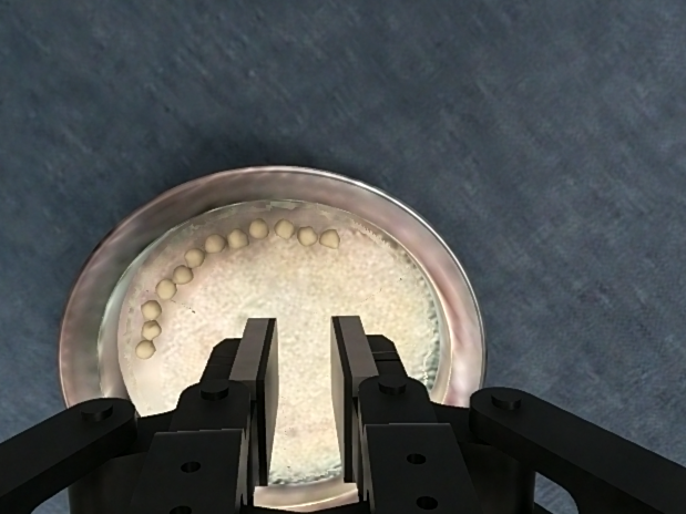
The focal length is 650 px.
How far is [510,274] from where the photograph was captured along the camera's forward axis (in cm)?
24.8

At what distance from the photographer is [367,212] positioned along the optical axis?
0.642ft

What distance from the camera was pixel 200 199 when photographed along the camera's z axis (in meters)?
0.189

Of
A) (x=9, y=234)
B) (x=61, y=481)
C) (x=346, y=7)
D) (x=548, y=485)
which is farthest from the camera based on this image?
(x=548, y=485)

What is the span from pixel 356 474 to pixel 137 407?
134mm

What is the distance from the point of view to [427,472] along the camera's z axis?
0.081 meters

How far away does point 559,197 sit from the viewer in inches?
9.38

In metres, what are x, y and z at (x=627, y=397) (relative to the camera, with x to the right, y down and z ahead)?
(0.117, 0.057, 0.270)

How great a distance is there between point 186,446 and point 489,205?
175 mm

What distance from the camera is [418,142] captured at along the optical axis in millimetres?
228

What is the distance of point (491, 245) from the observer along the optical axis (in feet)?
0.799

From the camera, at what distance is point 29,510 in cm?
8.8

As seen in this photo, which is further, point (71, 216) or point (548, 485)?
point (548, 485)

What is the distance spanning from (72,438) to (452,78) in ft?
0.562

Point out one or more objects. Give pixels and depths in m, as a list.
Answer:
- bowl (82, 371): 0.206 m

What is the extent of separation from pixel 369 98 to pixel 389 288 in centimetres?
6.6

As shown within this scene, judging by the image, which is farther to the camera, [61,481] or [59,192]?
[59,192]

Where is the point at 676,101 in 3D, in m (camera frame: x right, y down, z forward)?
(0.118, -0.055, 0.228)
